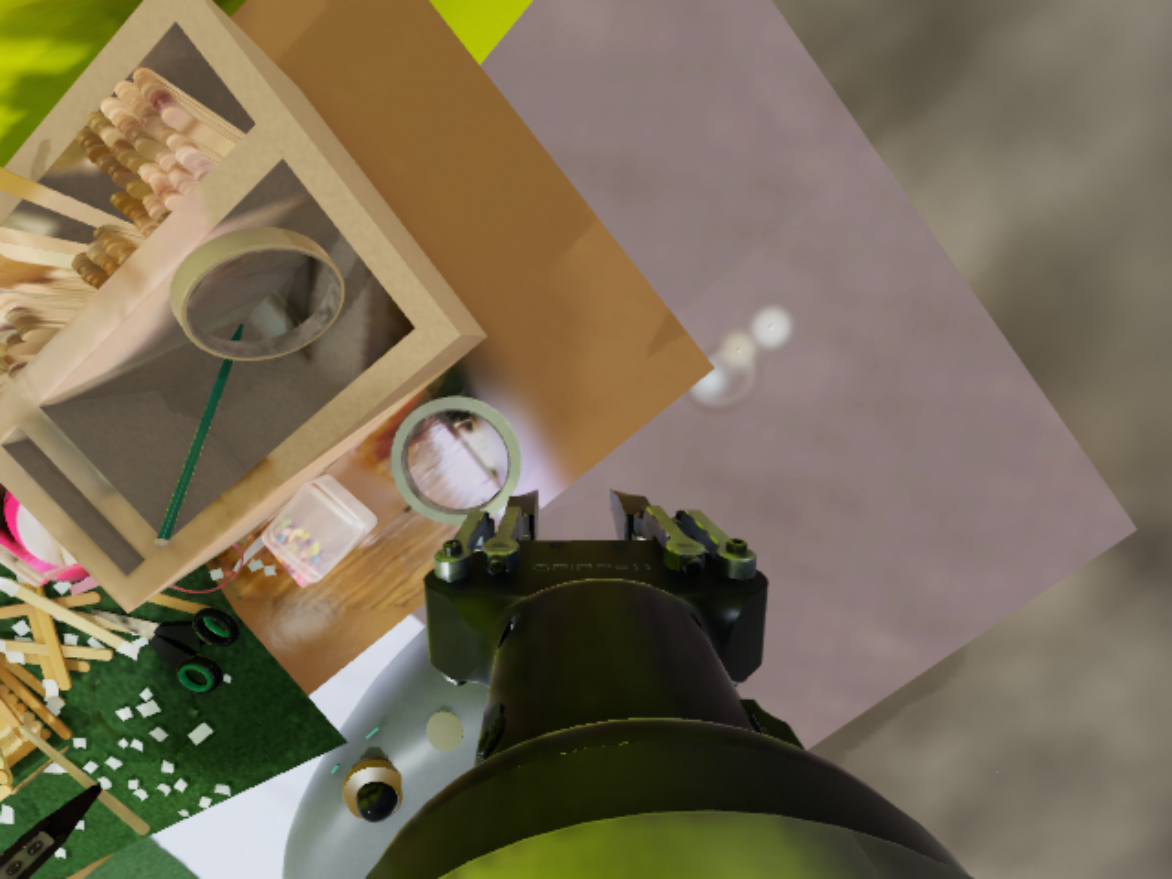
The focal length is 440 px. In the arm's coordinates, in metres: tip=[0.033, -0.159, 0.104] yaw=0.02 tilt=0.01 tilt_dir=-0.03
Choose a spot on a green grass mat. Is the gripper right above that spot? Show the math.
Green grass mat: at (292, 731)
Where the gripper would land: (566, 455)
Error right in the picture ≈ -0.235 m
Error up in the picture ≈ -0.235 m
Picture right, in the arm's axes = (cos(yaw), sin(yaw)) = (cos(0.02), sin(0.02)) = (1.000, 0.020)
Picture up, in the arm's axes = (-sin(yaw), cos(yaw)) = (-0.020, 1.000)
Move = error right × picture right + error up × picture up = -0.235 × (1.000, 0.020) + (-0.235) × (-0.020, 1.000) = (-0.230, -0.240) m
Goal = tip + move = (0.033, -0.159) + (-0.230, -0.240) = (-0.197, -0.399) m
Length of the move = √((-0.230)² + (-0.240)²) = 0.332 m
Lined up (within 0.02 m)? 0.332 ≥ 0.02, so no
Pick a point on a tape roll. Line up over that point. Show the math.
Tape roll: at (271, 348)
Where the gripper would land: (566, 455)
Error right in the picture ≈ -0.195 m
Error up in the picture ≈ 0.082 m
Picture right, in the arm's axes = (cos(yaw), sin(yaw)) = (cos(0.02), sin(0.02)) = (1.000, 0.020)
Picture up, in the arm's axes = (-sin(yaw), cos(yaw)) = (-0.020, 1.000)
Move = error right × picture right + error up × picture up = -0.195 × (1.000, 0.020) + 0.082 × (-0.020, 1.000) = (-0.197, 0.078) m
Goal = tip + move = (0.033, -0.159) + (-0.197, 0.078) = (-0.164, -0.081) m
Length of the move = √((-0.197)² + 0.078²) = 0.212 m
Already lined up (within 0.02 m)? 0.212 ≥ 0.02, so no
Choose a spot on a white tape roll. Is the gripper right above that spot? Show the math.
White tape roll: at (414, 495)
Where the gripper would land: (566, 455)
Error right in the picture ≈ -0.114 m
Error up in the picture ≈ -0.026 m
Picture right, in the arm's axes = (cos(yaw), sin(yaw)) = (cos(0.02), sin(0.02)) = (1.000, 0.020)
Picture up, in the arm's axes = (-sin(yaw), cos(yaw)) = (-0.020, 1.000)
Move = error right × picture right + error up × picture up = -0.114 × (1.000, 0.020) + (-0.026) × (-0.020, 1.000) = (-0.113, -0.028) m
Goal = tip + move = (0.033, -0.159) + (-0.113, -0.028) = (-0.080, -0.187) m
Length of the move = √((-0.113)² + (-0.028)²) = 0.116 m
Lined up (within 0.02 m)? 0.116 ≥ 0.02, so no
